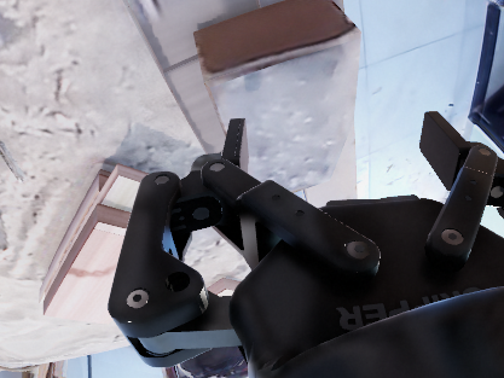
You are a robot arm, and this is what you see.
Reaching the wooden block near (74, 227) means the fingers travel 20cm to the left, 12cm down and 4cm forward.
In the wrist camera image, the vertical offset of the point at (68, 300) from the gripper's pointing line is 19cm down.
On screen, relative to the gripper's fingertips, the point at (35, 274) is lower.
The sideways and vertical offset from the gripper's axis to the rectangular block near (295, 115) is 2cm to the left and 2cm down.
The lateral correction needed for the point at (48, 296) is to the left.
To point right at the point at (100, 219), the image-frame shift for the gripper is down.
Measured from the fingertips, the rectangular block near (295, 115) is 5cm away.
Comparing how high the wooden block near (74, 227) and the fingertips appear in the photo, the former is lower.
